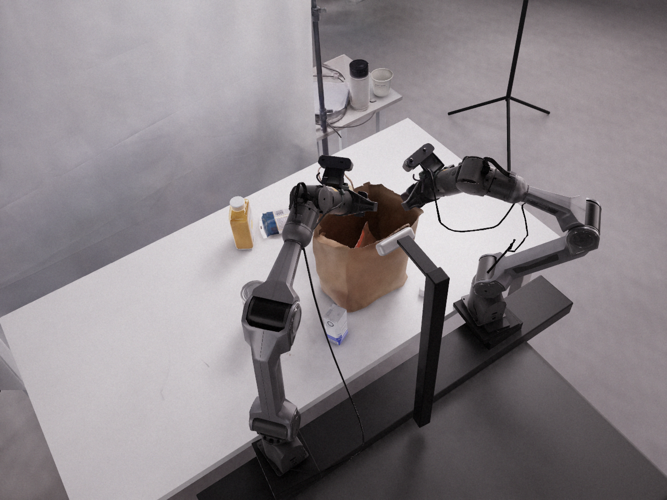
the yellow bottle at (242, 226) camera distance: 5.7 feet
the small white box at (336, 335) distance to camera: 5.1 feet
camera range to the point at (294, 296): 3.7 feet
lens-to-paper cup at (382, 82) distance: 8.0 feet
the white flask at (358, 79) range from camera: 7.7 feet
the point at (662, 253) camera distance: 8.8 feet
